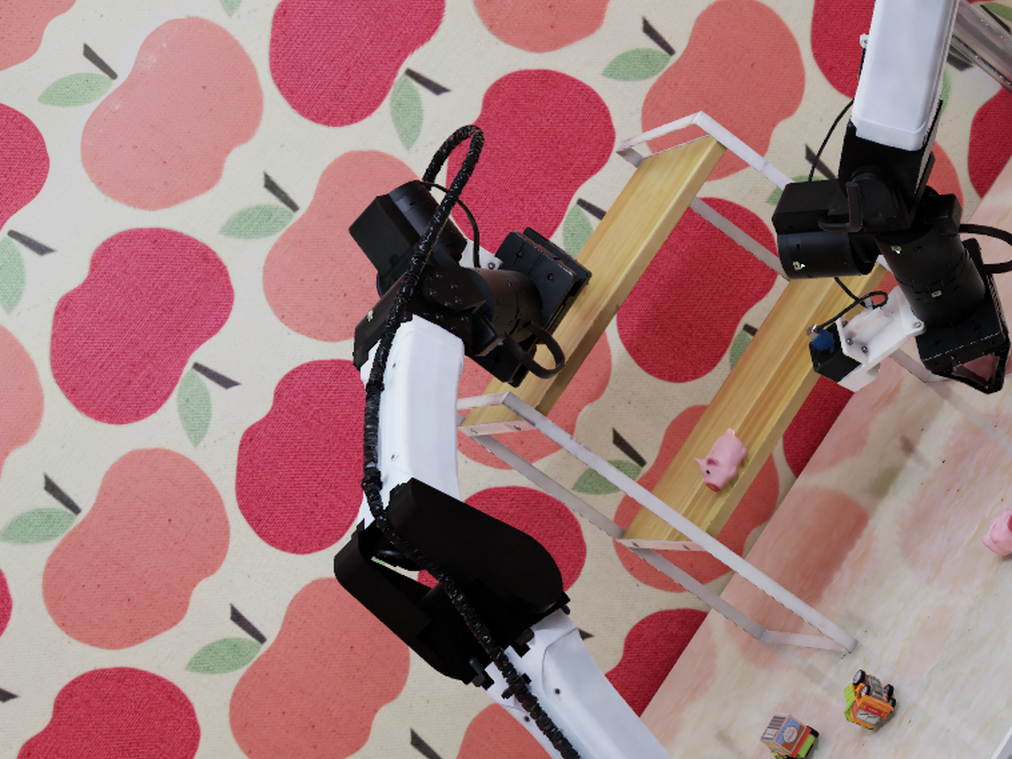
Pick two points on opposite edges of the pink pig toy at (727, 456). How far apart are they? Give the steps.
Actual span ≈ 4.2 cm
Edge pixels: (704, 478), (742, 443)
Apparent span = √((742 − 704)² + (478 − 443)²) = 52 px
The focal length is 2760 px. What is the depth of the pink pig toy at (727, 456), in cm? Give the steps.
Depth = focal length × actual span / apparent span = 2760 × 4.2 / 52 = 222.9 cm
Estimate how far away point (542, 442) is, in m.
2.595
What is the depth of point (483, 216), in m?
2.590
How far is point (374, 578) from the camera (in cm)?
181.6
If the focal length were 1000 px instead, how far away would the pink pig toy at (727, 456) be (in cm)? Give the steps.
Depth = focal length × actual span / apparent span = 1000 × 4.2 / 52 = 80.8 cm
